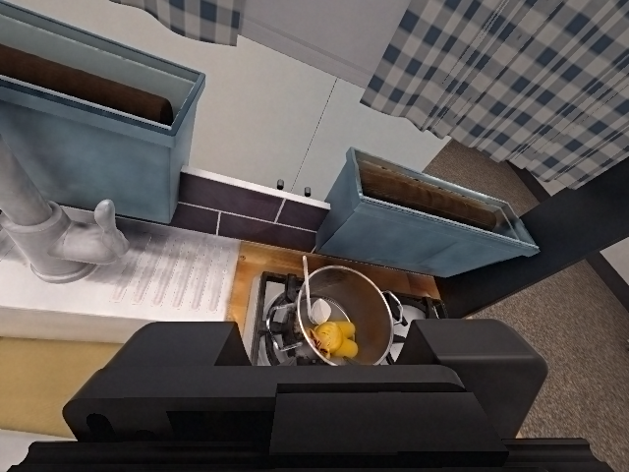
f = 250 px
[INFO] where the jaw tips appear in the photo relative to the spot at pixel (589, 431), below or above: Above
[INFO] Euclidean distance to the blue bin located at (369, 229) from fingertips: 139 millimeters
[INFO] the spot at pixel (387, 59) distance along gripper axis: 90 millimeters
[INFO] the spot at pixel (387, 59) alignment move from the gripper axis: Right by 46 millimeters; up by 173 millimeters
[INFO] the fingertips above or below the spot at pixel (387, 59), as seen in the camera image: Below
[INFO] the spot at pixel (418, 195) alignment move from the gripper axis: Right by 113 millimeters; up by 64 millimeters
